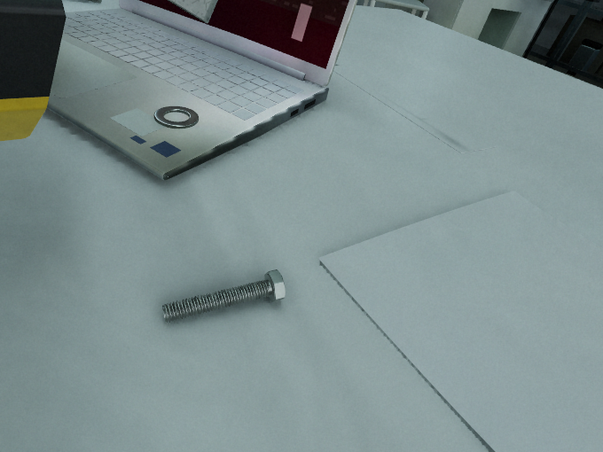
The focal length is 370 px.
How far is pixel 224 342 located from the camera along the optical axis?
176 millimetres

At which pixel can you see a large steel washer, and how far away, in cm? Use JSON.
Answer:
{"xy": [180, 124], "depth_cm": 29.8}

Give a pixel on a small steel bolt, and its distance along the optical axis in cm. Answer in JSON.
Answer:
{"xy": [201, 305], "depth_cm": 17.8}

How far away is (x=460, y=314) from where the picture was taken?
0.219 metres

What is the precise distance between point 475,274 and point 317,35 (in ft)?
1.003

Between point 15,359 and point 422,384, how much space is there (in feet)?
0.603

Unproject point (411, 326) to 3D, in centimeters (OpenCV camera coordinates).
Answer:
(6.0, 5.5, 20.4)

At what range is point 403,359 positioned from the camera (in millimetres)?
189

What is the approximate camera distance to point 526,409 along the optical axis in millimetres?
179

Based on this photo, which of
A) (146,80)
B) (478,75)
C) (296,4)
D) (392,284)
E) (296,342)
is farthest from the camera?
(478,75)

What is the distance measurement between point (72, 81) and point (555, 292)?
0.423m

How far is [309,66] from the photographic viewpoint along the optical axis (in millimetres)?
420

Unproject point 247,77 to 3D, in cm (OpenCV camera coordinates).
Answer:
(-6.0, -16.3, 40.0)

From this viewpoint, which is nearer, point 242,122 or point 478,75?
point 242,122

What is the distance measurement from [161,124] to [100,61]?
0.466ft

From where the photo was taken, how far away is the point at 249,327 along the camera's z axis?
185 mm

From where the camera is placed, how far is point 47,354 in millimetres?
154

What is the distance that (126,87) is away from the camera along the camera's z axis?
13.15 inches

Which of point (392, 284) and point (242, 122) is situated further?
point (242, 122)
